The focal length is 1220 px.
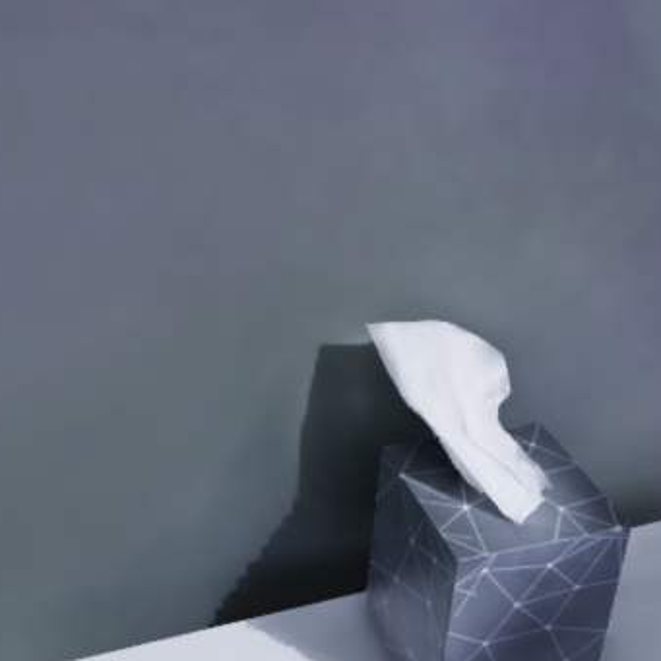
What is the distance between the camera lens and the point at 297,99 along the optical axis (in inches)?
24.95

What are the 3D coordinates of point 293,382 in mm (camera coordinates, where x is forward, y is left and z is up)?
(722, 22, -31)

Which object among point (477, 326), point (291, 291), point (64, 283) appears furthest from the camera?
point (477, 326)

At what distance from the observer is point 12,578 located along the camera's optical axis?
28.14 inches

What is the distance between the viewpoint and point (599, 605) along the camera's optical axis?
27.41 inches

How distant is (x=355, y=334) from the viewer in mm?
722

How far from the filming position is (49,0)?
0.56 m

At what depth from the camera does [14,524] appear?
2.285 ft

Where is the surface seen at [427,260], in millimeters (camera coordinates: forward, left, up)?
(715, -57, 41)

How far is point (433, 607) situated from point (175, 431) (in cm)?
17.7

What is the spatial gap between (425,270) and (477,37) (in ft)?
0.46

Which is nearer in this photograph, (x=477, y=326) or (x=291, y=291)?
(x=291, y=291)

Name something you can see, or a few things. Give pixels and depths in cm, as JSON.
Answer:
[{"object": "tissue box", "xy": [535, 611], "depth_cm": 68.0}]

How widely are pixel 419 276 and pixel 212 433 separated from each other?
153 millimetres

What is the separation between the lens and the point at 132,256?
2.107ft

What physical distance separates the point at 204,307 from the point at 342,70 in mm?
148

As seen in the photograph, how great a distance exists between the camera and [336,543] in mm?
799
